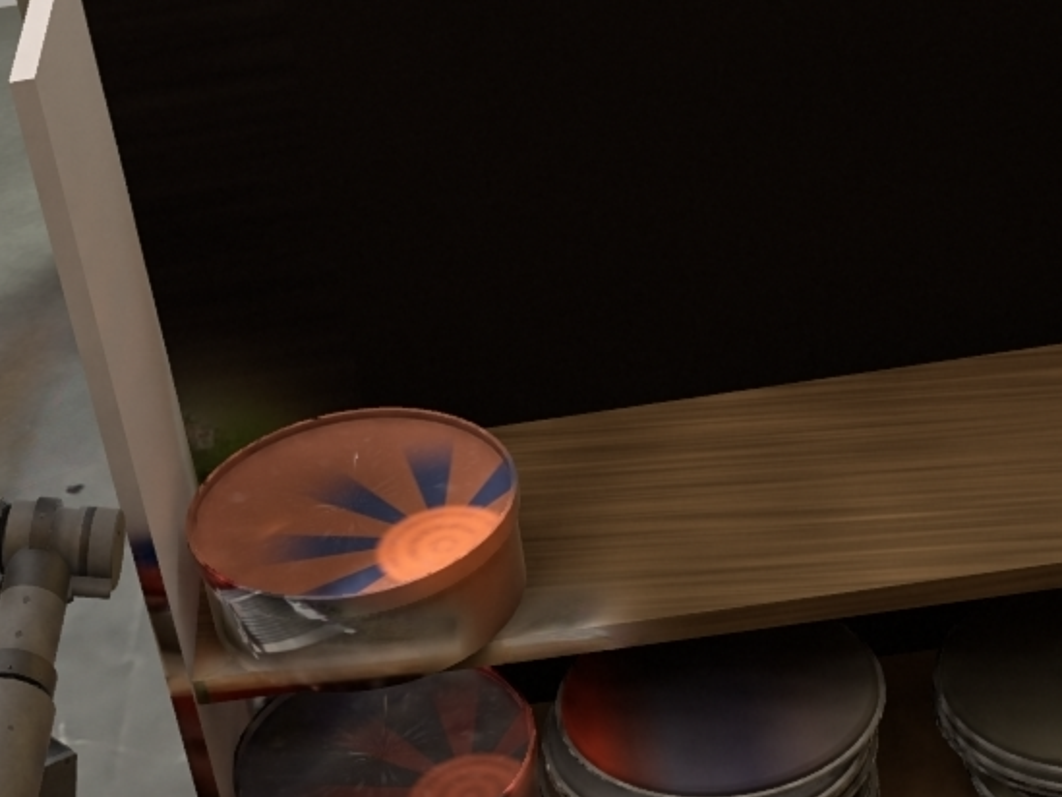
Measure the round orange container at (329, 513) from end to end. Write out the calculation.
Real size ≈ 23.2 cm
Edge pixels: (203, 581), (517, 518)
Size in the image = √((517 − 203)² + (581 − 518)²) = 320 px
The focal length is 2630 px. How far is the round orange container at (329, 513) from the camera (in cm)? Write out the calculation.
Distance from the camera = focal length × real size ÷ size in the image = 2630 × 23.2 ÷ 320 = 190.7 cm
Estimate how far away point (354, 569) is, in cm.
188.4
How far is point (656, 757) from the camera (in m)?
1.95
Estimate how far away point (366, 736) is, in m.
2.08
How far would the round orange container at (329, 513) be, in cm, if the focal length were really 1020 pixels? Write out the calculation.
Distance from the camera = focal length × real size ÷ size in the image = 1020 × 23.2 ÷ 320 = 74.0 cm
